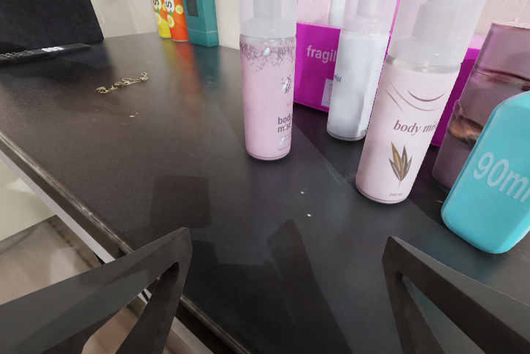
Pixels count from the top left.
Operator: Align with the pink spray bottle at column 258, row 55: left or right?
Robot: Looks like left.
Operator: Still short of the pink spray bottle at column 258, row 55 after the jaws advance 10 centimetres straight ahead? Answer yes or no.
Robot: yes
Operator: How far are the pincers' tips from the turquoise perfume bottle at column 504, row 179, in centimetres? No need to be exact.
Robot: Around 16 centimetres to the turquoise perfume bottle at column 504, row 179.
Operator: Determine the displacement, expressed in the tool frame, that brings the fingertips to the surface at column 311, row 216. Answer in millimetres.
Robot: The hand-frame displacement from the fingertips to the surface at column 311, row 216 is 19 millimetres to the right, 59 millimetres down and 104 millimetres forward.
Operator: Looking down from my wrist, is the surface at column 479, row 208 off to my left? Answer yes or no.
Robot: no
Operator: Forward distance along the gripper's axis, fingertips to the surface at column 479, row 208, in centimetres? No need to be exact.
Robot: Roughly 8 centimetres.
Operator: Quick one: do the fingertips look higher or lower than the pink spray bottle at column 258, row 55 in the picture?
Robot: The fingertips are lower in the picture.
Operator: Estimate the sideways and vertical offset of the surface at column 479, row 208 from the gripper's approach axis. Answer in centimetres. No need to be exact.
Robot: The in-plane displacement from the gripper axis to the surface at column 479, row 208 amounts to 14 centimetres to the right and 3 centimetres down.
